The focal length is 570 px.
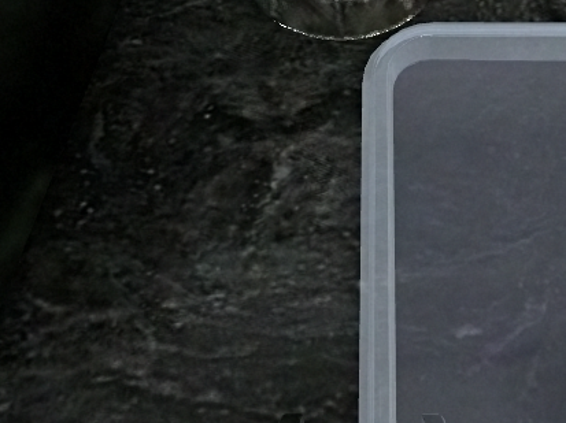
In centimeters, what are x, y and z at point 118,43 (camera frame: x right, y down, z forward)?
(-7.1, -7.4, 26.9)

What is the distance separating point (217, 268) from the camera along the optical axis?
22.4 cm

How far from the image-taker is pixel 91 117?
0.256 meters

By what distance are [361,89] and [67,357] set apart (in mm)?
156

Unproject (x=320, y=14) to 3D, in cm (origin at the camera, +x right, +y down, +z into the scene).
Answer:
(1.8, -8.8, 25.9)

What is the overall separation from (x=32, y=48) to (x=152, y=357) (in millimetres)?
120

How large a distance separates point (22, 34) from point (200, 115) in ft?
0.224

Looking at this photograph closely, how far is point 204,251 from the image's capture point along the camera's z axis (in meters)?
0.227

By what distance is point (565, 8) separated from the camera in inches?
9.67

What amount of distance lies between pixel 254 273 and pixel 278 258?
11 mm

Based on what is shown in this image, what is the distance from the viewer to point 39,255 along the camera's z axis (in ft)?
0.774

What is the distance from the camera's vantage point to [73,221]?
0.239 metres

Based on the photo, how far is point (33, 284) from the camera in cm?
23.2

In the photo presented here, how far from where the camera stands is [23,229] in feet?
0.767

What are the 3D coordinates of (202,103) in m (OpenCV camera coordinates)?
(-0.033, -0.046, 0.252)

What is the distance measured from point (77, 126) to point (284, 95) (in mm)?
88

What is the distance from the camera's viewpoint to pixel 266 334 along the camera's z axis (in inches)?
8.33
